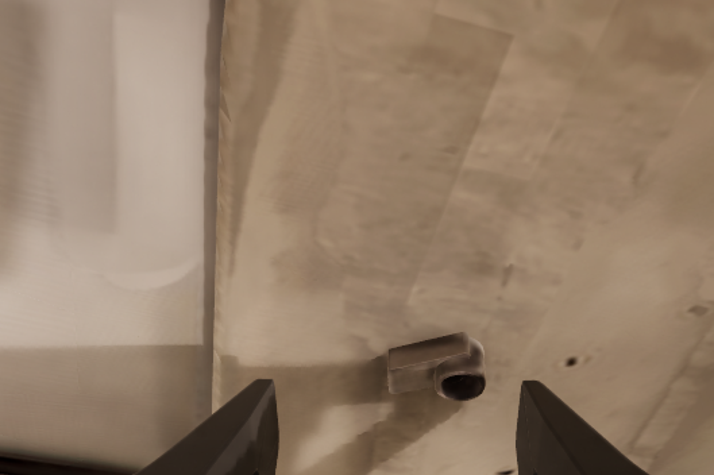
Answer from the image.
(1) What's the camera's distance to the point at (258, 331) (m)?
Solution: 0.119 m
(2) What's the camera's distance to the point at (100, 257) (m)?
Solution: 0.118 m
(3) Measure the sideways offset of the point at (258, 331) from the jaws. (in m)
Solution: 0.025 m to the left
